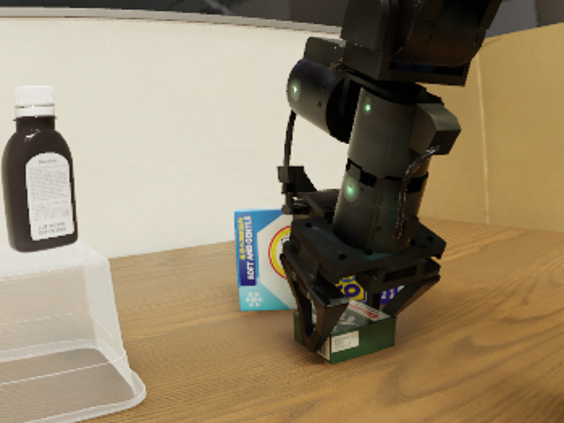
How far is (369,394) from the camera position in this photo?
1.079ft

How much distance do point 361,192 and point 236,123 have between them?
0.57 m

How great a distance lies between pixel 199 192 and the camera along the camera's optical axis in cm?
84.8

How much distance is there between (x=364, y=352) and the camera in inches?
15.39

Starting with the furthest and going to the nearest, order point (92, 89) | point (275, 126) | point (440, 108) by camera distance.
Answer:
point (275, 126) → point (92, 89) → point (440, 108)

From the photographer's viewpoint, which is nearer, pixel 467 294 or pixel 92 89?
pixel 467 294

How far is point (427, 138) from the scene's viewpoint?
0.967 feet

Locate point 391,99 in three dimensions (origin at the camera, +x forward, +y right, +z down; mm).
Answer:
(307, 67, -68)

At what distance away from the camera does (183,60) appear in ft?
2.65

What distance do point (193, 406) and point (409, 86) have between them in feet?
0.82

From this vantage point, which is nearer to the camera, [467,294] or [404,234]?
[404,234]

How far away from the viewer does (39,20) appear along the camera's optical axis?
0.67 metres

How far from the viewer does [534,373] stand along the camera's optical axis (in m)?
0.33

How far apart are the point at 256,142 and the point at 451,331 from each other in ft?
1.83

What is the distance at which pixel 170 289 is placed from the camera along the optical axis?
0.60m

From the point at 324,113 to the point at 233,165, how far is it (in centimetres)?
53.6

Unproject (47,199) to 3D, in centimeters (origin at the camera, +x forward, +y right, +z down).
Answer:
(32.7, -15.9, -0.6)
